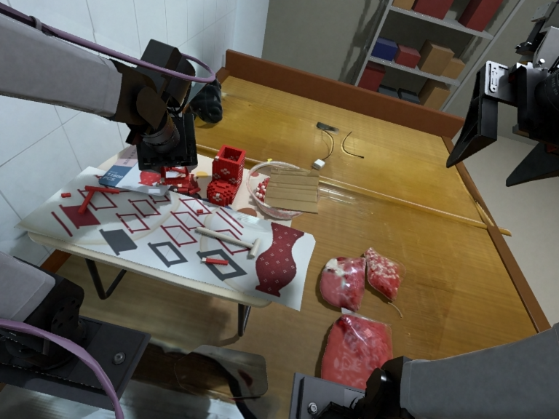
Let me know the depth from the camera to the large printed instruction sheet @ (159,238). About 20.4 inches.
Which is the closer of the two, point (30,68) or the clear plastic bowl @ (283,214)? That's point (30,68).
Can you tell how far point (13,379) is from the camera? Around 13.3 inches.
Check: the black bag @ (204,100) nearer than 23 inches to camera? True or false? false
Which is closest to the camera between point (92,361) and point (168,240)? Point (92,361) is nearer.
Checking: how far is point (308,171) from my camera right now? 26.5 inches or so.
